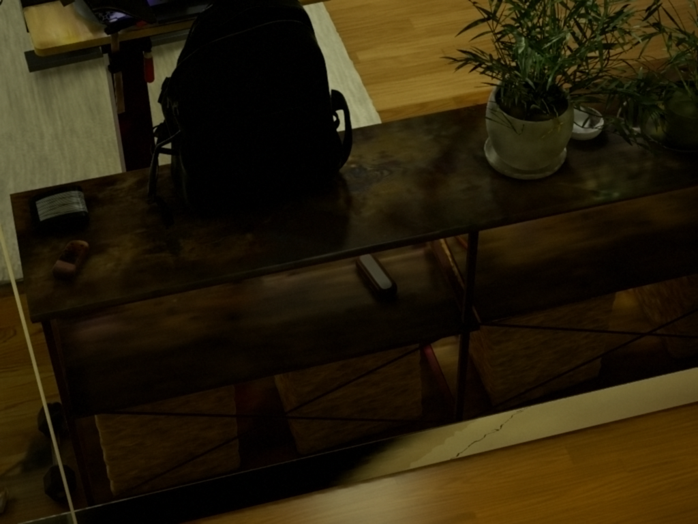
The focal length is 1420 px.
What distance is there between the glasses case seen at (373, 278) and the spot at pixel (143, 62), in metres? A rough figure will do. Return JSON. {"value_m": 0.7}
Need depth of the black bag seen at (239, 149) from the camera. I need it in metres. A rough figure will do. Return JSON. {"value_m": 2.7}
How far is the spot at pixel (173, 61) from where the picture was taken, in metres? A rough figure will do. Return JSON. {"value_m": 4.4}
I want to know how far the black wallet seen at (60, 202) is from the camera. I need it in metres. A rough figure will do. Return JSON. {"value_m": 2.9}
